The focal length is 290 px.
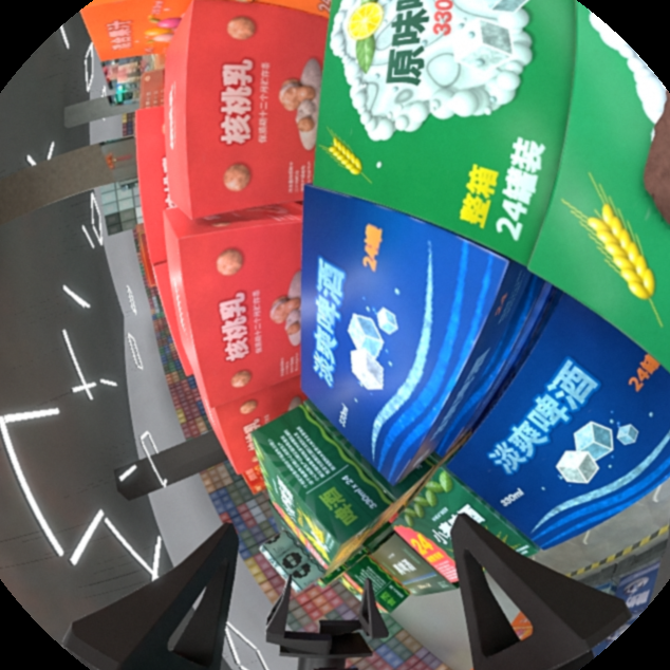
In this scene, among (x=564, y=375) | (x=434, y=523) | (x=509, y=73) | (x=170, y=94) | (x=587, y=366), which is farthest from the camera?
(x=434, y=523)

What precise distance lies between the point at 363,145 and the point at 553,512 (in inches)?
22.17

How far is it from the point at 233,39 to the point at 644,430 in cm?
71.1

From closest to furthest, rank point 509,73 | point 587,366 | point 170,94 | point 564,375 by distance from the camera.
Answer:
point 509,73 < point 587,366 < point 564,375 < point 170,94

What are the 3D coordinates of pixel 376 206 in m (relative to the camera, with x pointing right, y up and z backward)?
(0.042, 0.128, -0.263)

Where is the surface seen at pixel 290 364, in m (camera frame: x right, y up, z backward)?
(-0.098, -0.064, -0.616)

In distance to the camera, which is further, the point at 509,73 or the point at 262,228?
the point at 262,228

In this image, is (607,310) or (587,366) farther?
(587,366)

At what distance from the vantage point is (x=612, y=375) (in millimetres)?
204

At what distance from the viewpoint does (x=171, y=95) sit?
298 millimetres

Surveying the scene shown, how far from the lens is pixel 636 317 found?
102 millimetres

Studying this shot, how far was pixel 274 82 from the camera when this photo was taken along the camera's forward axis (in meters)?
0.30

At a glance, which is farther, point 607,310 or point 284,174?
point 284,174

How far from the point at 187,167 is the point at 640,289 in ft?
1.58

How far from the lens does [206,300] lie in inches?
16.32

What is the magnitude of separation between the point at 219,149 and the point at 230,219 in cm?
12.7

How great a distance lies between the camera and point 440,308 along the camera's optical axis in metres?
0.25

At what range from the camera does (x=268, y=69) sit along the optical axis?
0.916 feet

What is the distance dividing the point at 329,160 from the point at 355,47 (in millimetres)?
142

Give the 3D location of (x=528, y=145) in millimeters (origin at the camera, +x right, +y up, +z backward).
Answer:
(131, 128, -131)

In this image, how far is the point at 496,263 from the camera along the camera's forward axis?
191 mm

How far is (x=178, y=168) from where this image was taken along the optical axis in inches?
13.92

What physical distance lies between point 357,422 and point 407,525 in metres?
0.45
